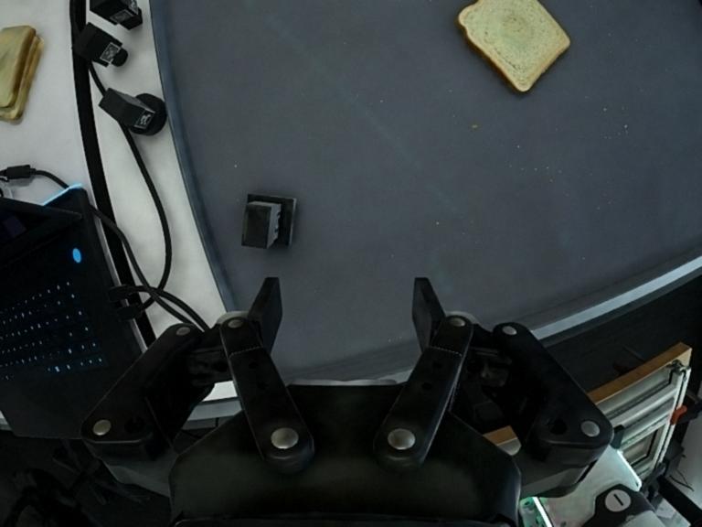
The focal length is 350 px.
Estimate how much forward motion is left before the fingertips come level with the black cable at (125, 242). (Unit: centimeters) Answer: 12.7
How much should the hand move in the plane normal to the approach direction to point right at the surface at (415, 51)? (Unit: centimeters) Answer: right 6.2, up 14.8
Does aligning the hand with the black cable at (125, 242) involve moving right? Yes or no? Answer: no
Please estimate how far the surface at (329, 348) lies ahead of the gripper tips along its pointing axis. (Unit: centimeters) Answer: 13.1
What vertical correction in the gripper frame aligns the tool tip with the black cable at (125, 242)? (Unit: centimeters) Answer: down 1.9
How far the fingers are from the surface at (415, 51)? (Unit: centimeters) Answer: 24.6
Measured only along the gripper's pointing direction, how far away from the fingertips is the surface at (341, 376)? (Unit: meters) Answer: 0.113
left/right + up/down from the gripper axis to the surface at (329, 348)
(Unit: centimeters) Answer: left 2.0, down 13.5
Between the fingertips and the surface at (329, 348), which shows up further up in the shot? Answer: the fingertips
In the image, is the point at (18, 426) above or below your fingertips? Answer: below
